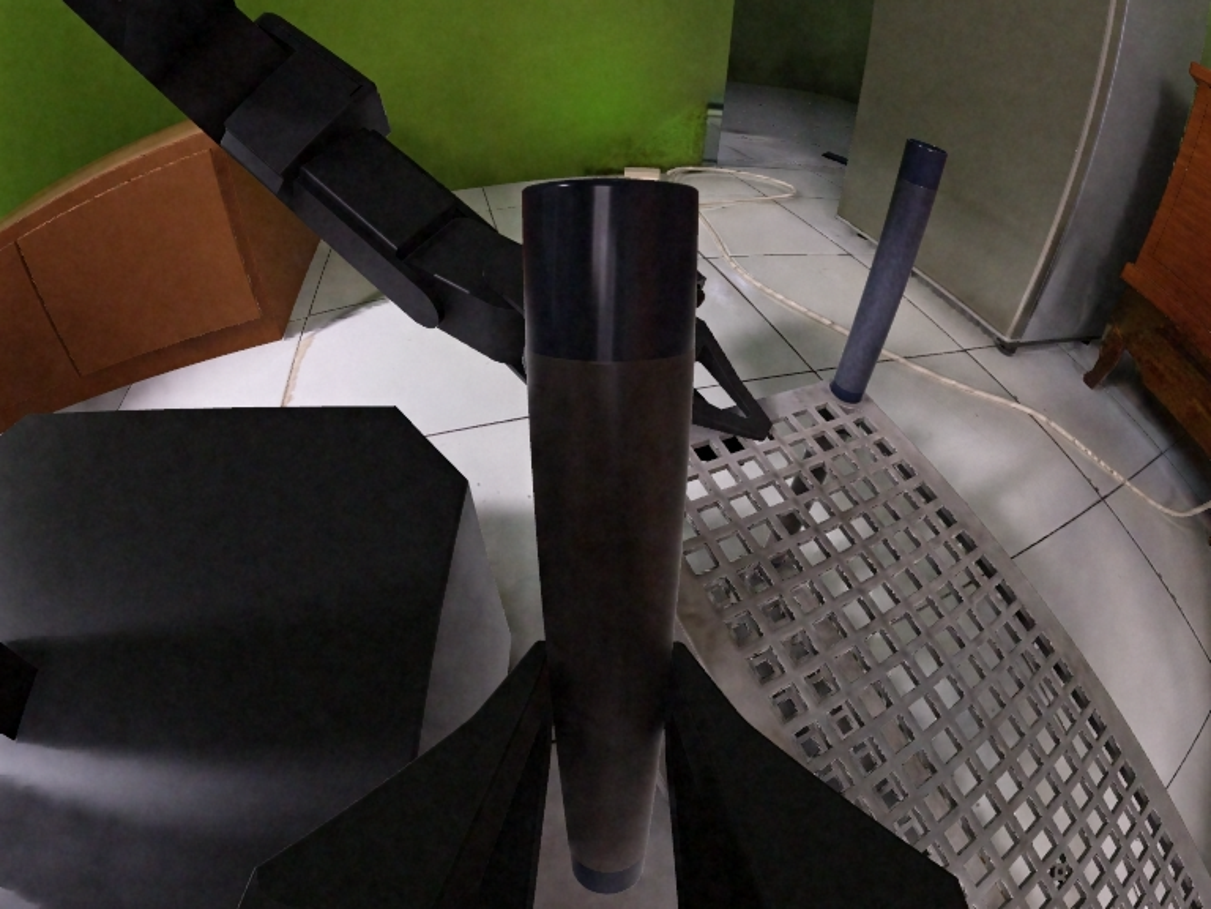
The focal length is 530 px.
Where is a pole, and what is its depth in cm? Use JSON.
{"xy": [611, 475], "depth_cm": 6.9}
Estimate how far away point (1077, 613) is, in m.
0.47
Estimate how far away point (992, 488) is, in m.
0.61
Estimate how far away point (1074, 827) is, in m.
0.14
